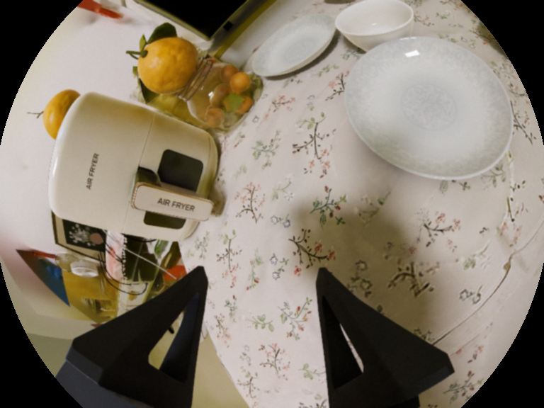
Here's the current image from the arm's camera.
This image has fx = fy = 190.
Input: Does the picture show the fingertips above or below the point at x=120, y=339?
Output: above
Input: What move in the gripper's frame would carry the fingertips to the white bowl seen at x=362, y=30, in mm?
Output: 137 millimeters to the right, 224 millimeters up, 199 millimeters forward
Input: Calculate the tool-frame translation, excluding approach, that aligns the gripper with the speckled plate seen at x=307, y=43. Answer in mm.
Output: 66 millimeters to the right, 215 millimeters up
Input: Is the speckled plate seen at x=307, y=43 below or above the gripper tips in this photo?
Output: above
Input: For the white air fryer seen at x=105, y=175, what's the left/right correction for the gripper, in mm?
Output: 217 millimeters to the left
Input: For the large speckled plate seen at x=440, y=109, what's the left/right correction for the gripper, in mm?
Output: 163 millimeters to the right
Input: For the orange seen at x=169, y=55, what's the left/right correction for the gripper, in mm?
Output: 128 millimeters to the left
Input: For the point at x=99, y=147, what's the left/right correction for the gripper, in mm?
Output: 220 millimeters to the left
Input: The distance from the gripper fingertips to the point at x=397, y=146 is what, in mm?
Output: 150 millimeters
